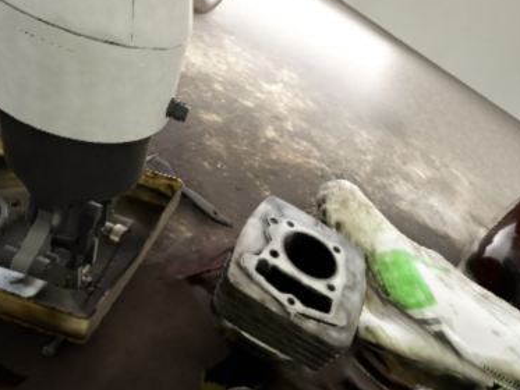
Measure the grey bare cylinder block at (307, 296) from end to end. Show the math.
True size ~ 13.0 cm
Edges: (228, 254), (358, 323)
Size in the image = sqrt((358 - 228)**2 + (323 - 254)**2) = 147 px
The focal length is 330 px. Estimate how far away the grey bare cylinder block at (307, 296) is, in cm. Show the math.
Distance = focal length * true size / size in the image = 330 * 13.0 / 147 = 29.2 cm
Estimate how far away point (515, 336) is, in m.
0.397
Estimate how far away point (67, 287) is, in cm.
26.7
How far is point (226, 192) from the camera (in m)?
0.487
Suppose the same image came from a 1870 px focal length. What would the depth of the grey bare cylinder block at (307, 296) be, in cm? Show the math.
Distance = focal length * true size / size in the image = 1870 * 13.0 / 147 = 165.4 cm
